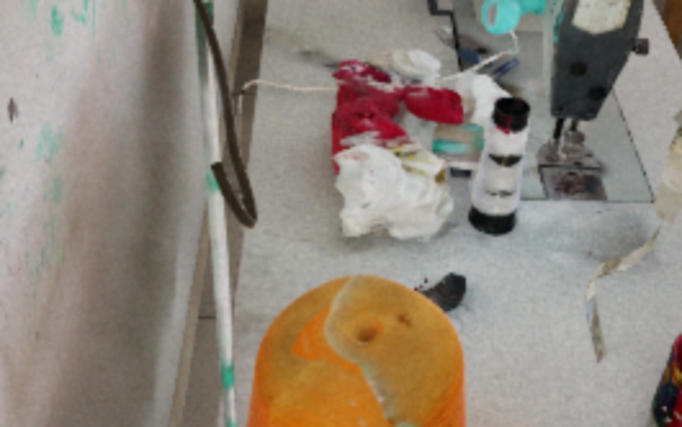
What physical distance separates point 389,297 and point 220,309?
249 millimetres

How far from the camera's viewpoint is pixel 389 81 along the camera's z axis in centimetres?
99.1

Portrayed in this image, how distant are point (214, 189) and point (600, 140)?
80.7 cm

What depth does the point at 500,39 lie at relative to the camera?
122.5cm

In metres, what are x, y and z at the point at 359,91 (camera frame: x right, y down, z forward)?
(0.019, -0.126, 1.000)

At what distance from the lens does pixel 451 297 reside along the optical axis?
34.07 inches

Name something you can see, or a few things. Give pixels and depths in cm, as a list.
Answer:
- cream measuring tape [680,163]: 52.9 cm
- crumpled red cloth [364,88]: 99.0 cm

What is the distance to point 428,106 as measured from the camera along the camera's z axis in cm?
93.0

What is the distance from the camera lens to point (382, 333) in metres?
0.588

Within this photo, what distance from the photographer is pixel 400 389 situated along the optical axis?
56.0 centimetres

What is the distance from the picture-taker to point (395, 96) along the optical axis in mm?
954

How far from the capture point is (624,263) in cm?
57.9

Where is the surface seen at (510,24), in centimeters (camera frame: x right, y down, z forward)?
(16.7, -18.6, 94.5)
